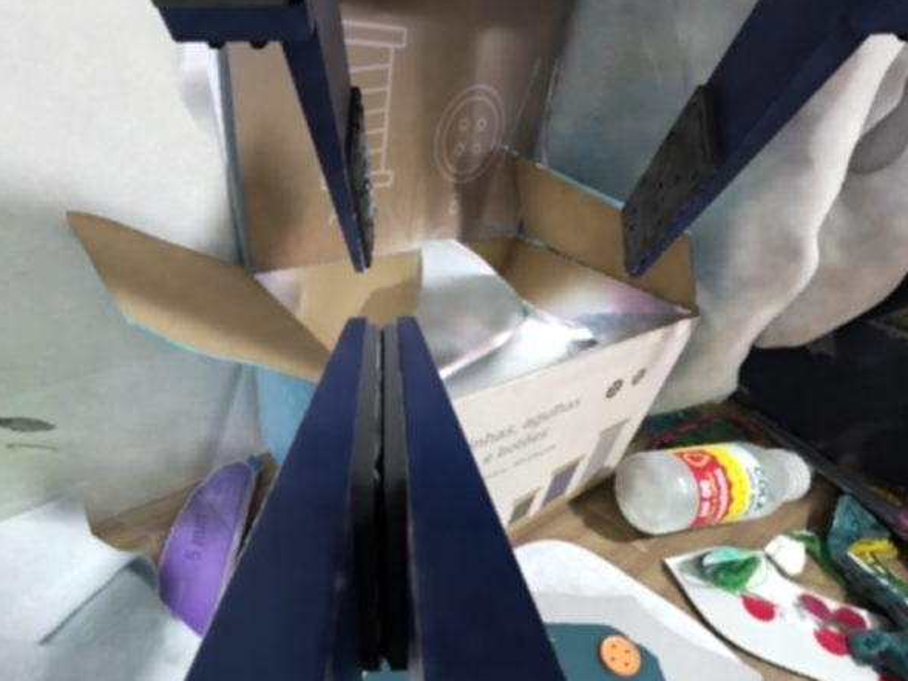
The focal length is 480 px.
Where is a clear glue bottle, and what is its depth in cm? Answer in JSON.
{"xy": [675, 504], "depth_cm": 20.6}
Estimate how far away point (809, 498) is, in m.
0.248
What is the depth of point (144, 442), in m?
0.235
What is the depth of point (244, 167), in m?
0.176
